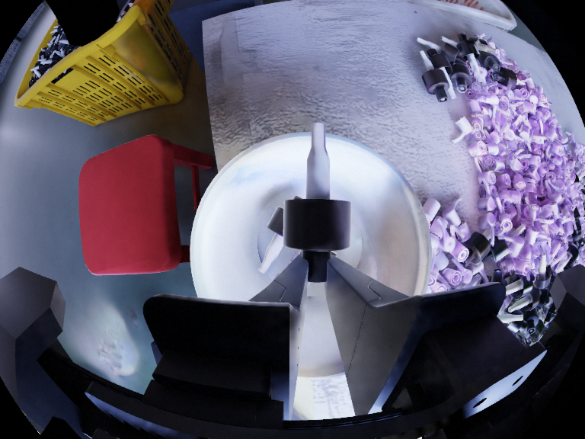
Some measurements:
Along the viewing direction, how far away is the yellow crate seen at (131, 34)?
approximately 28.4 centimetres
Checking: how far is the black fitting seen at (327, 223) from my camera right now?
approximately 8.8 centimetres
Please tell me the depth of the spot at (254, 79) as seen from the camera.
approximately 21.5 centimetres
Is the spot at (334, 254) out past 8 centimetres from the camera?
yes
Report the point-to-point distance between the yellow crate seen at (131, 34) and the spot at (254, 79).
approximately 39.1 centimetres
